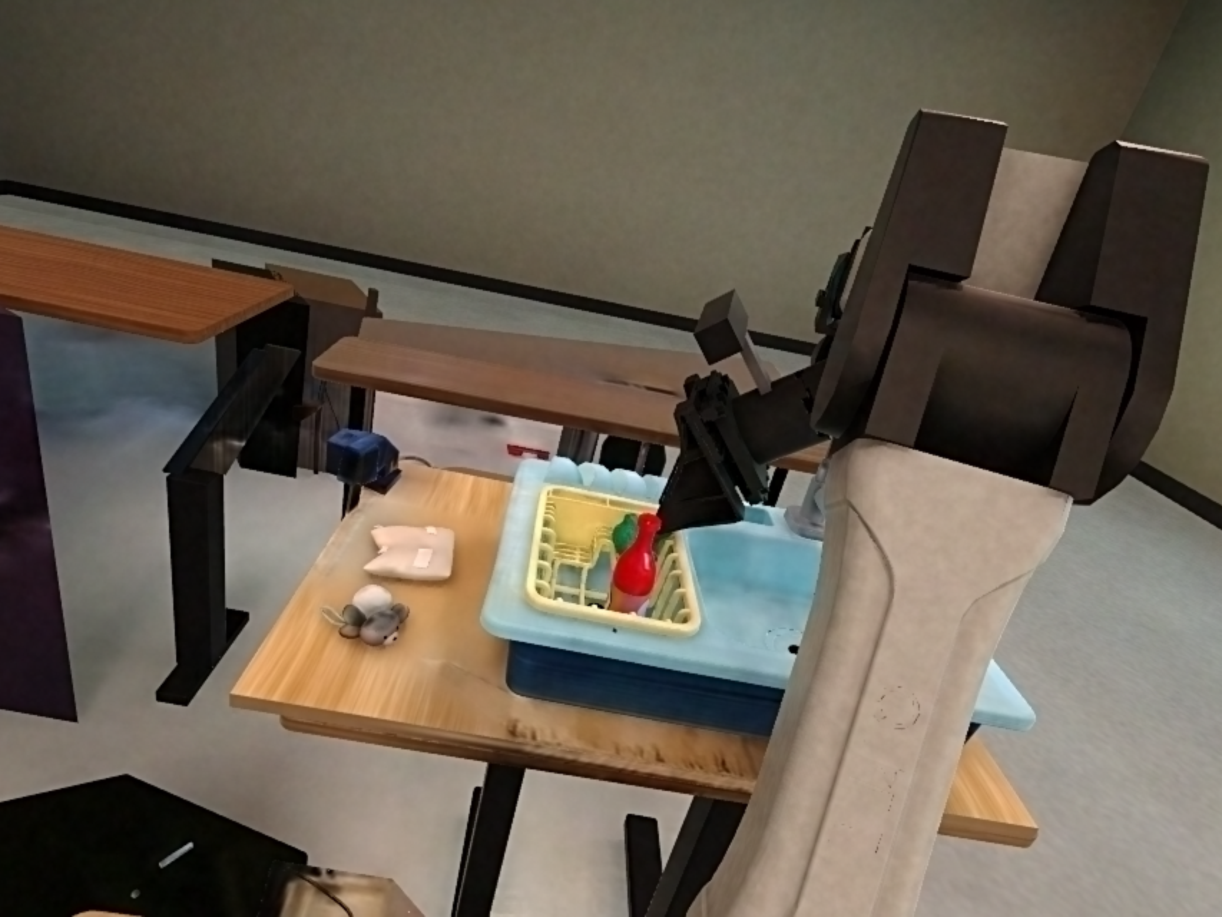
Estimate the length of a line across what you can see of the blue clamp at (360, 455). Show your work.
Actual span ≈ 8.0 cm
Opposite edges: (347, 428), (377, 492)
Span in the image = sqrt((377 - 347)^2 + (492 - 428)^2) = 71 px
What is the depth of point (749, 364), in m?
0.496
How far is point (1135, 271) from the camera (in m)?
0.212
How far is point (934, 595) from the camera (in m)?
0.209
